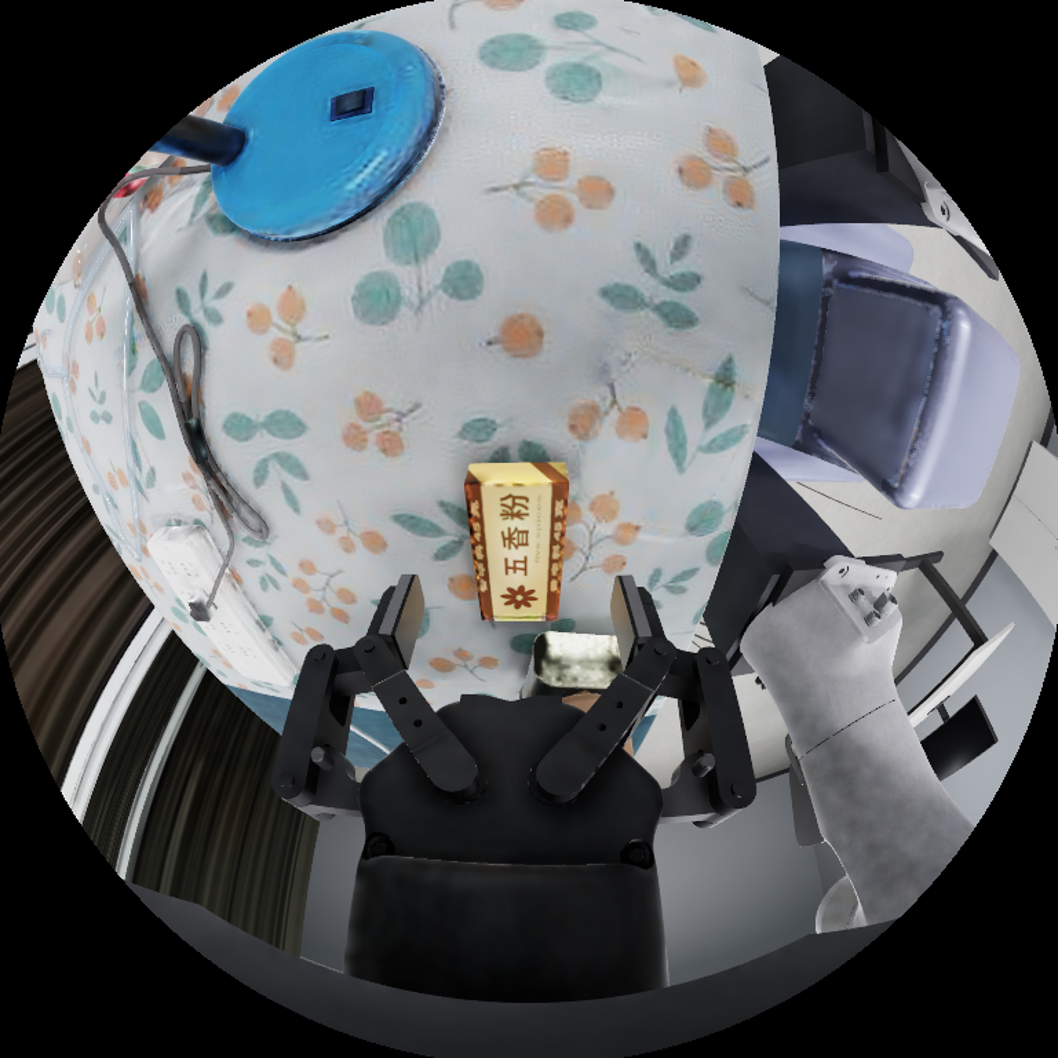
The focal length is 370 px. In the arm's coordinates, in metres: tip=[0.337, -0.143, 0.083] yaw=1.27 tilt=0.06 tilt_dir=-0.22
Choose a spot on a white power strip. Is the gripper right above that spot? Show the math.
White power strip: pixel (251, 644)
Spot straight below the gripper: (518, 514)
Offset right in the picture ≈ -0.286 m
Offset up in the picture ≈ -0.158 m
Picture right, in the arm's axes = (cos(yaw), sin(yaw)) = (cos(1.27), sin(1.27)) = (0.296, 0.955)
Picture up, in the arm's axes = (-sin(yaw), cos(yaw)) = (-0.955, 0.296)
Move = offset right × picture right + offset up × picture up = -0.286 × (0.296, 0.955) + (-0.158) × (-0.955, 0.296) = (0.066, -0.320) m
Target = tip + move = (0.337, -0.143) + (0.066, -0.320) = (0.403, -0.463) m
Length of the move = √(0.066² + (-0.320)²) = 0.327 m
Lined up (within 0.02 m)? 0.327 ≥ 0.02, so no
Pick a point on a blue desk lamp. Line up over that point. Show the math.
Blue desk lamp: pixel (374, 154)
Spot straight below the gripper: (518, 514)
Offset right in the picture ≈ -0.062 m
Offset up in the picture ≈ 0.194 m
Picture right, in the arm's axes = (cos(yaw), sin(yaw)) = (cos(1.27), sin(1.27)) = (0.296, 0.955)
Picture up, in the arm's axes = (-sin(yaw), cos(yaw)) = (-0.955, 0.296)
Move = offset right × picture right + offset up × picture up = -0.062 × (0.296, 0.955) + 0.194 × (-0.955, 0.296) = (-0.204, -0.002) m
Target = tip + move = (0.337, -0.143) + (-0.204, -0.002) = (0.133, -0.145) m
Length of the move = √((-0.204)² + (-0.002)²) = 0.204 m
Lined up before moving (within 0.02 m)? 0.204 ≥ 0.02, so no
